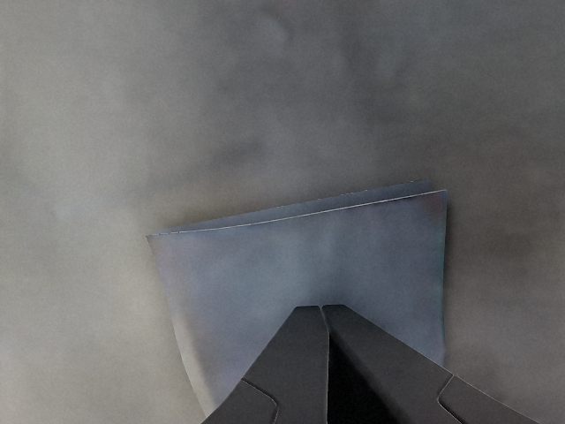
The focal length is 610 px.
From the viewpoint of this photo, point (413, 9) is 10.4 cm away.
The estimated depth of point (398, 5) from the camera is 10.4 cm.
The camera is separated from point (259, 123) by 11.1 cm.
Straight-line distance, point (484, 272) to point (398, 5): 5.1 cm.
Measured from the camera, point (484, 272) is 11.5 cm away.
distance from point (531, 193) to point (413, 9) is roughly 3.9 cm
